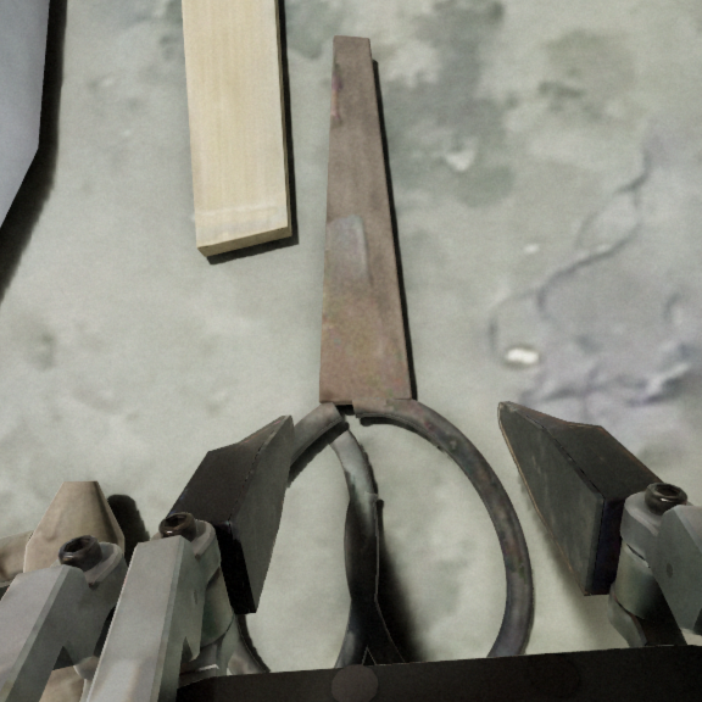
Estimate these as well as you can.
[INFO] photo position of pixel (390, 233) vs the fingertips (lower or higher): higher
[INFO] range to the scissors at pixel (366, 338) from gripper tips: 42mm
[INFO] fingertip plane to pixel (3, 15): 88mm
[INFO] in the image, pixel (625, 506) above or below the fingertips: below
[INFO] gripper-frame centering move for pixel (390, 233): 1mm to the right, 47mm up
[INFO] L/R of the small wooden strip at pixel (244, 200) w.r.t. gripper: left
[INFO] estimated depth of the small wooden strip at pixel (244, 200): 177mm
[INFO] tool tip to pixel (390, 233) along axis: 58mm
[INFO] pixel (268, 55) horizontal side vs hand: left
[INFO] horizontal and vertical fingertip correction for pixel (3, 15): 140mm to the left, 120mm up
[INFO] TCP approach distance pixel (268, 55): 93mm
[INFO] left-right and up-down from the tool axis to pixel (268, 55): 45mm to the left, 109mm up
